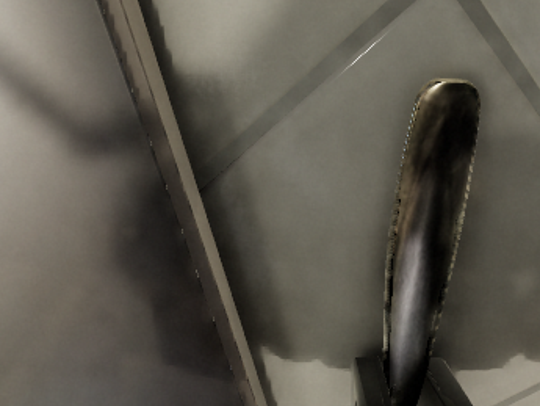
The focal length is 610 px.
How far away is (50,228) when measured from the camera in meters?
0.12

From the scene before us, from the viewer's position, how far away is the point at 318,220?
0.14 meters

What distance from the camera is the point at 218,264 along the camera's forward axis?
138 mm

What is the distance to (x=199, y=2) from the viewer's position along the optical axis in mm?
116

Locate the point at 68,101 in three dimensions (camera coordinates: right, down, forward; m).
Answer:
(-0.034, -0.016, 0.107)

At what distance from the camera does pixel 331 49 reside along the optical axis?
119 mm

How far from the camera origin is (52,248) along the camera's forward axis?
119mm

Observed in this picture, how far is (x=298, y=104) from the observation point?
126 millimetres

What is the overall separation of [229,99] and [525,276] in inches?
3.26

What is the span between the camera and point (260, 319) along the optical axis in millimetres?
156

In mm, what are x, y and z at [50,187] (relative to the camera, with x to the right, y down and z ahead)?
(-39, -2, 113)

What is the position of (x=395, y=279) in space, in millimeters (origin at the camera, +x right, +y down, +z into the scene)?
(30, 18, 140)

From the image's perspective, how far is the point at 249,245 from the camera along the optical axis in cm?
14.4
